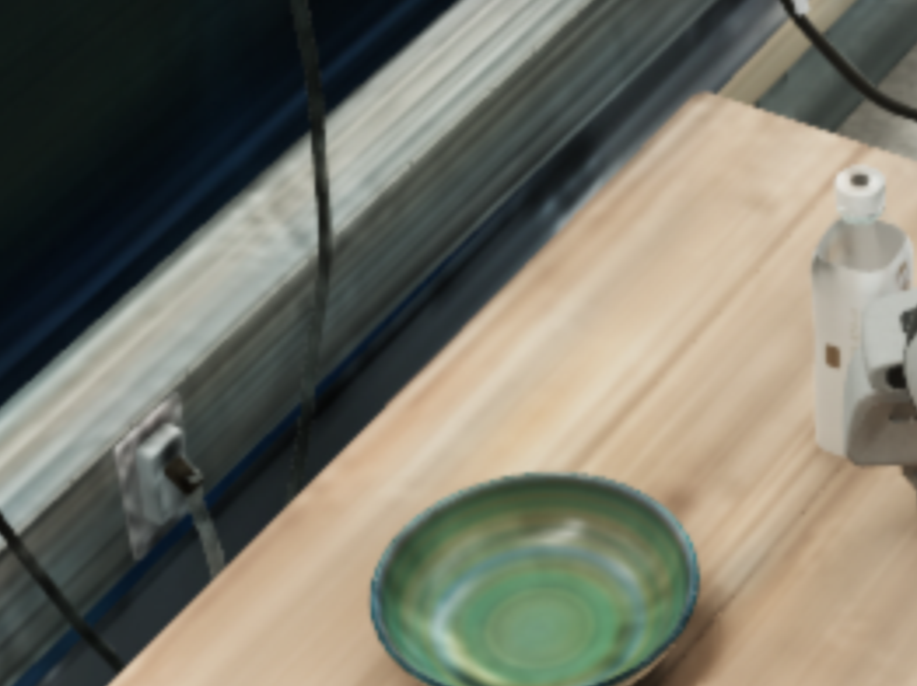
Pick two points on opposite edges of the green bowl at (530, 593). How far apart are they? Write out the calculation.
Actual size ≈ 20.3 cm
Edges: (371, 593), (699, 593)
Size in pixels = 699 - 371 = 328 px
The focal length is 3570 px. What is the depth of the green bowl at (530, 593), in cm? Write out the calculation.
Depth = focal length * actual size / size in pixels = 3570 * 20.3 / 328 = 220.9 cm
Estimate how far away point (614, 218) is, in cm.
255.8
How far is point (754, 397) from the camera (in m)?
2.410
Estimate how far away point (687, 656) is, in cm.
222.5
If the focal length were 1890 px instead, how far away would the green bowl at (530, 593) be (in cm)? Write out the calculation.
Depth = focal length * actual size / size in pixels = 1890 * 20.3 / 328 = 117.0 cm
